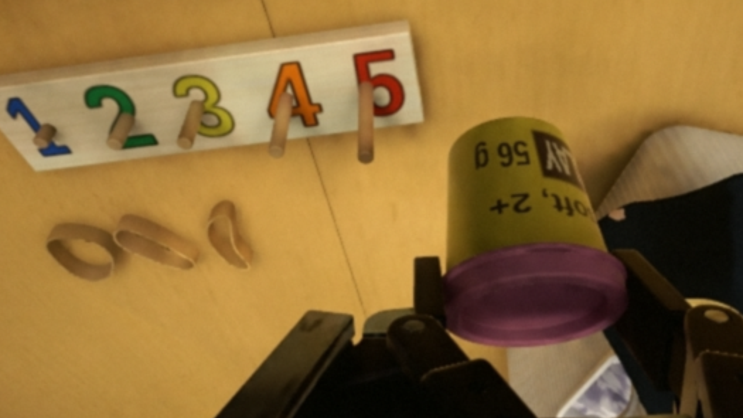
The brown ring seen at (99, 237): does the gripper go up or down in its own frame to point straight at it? down
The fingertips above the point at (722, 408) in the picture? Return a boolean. true
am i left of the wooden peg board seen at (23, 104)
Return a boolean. false
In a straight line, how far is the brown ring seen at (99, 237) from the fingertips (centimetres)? 30.4 cm
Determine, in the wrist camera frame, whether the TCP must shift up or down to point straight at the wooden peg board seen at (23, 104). up
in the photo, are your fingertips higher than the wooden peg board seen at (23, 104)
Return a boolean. false
